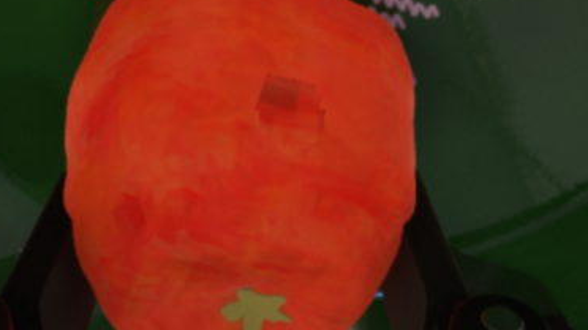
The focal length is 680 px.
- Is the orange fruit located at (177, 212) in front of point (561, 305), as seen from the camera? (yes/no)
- Yes.
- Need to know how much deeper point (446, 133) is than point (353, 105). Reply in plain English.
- The camera's distance to point (446, 133) is greater than its distance to point (353, 105) by 44 millimeters.
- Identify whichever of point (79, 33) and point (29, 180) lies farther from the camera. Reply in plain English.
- Comparing how far point (79, 33) and point (29, 180) are from the camera, the farther is point (29, 180).
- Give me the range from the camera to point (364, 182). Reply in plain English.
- The camera sees point (364, 182) at a depth of 100 millimeters.
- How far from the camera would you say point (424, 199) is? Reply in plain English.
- Looking through the camera, point (424, 199) is about 113 millimeters away.
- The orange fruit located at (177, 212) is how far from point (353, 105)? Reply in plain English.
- distance from point (353, 105) to the orange fruit located at (177, 212) is roughly 32 millimeters
